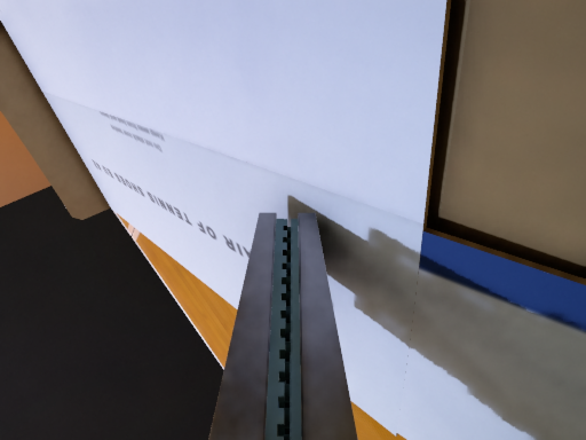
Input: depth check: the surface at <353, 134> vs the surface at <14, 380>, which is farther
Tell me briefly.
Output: The surface at <14, 380>.
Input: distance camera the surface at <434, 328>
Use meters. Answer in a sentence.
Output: It's about 0.085 m away.
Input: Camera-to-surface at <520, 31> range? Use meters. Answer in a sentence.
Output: That's 0.047 m.
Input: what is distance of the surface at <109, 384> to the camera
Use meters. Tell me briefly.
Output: Estimated at 1.030 m.
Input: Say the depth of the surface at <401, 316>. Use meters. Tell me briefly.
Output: Close to 0.091 m.
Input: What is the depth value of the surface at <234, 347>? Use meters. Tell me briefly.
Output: Somewhere near 0.064 m.
